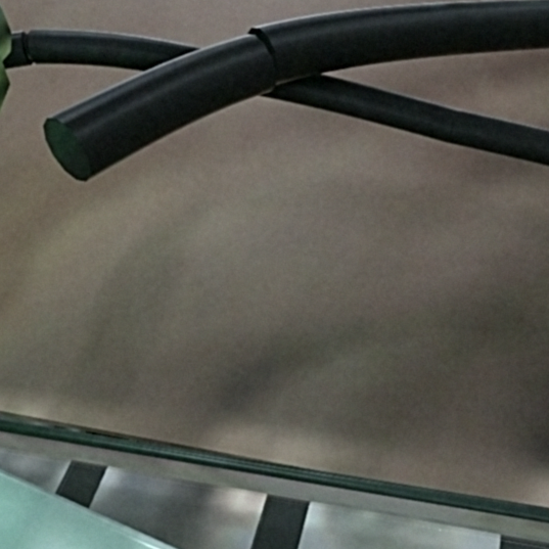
Q1. What is the Euclidean distance between the point at (411,367) and the point at (311,456) (millimetres)?
A1. 25 mm

Q2. What is the Euclidean distance between the point at (196,105) and the point at (265,215)?
a. 16 mm
b. 120 mm
c. 61 mm
d. 31 mm
A2. c.

Q3. What is the Euclidean distance between the point at (438,474) and the point at (438,241)?
a. 6 mm
b. 25 mm
c. 12 mm
d. 51 mm
A3. d.

Q4. From this vantage point, how far off is the point at (196,105)?
a. 188 mm
b. 108 mm
c. 327 mm
A4. b.

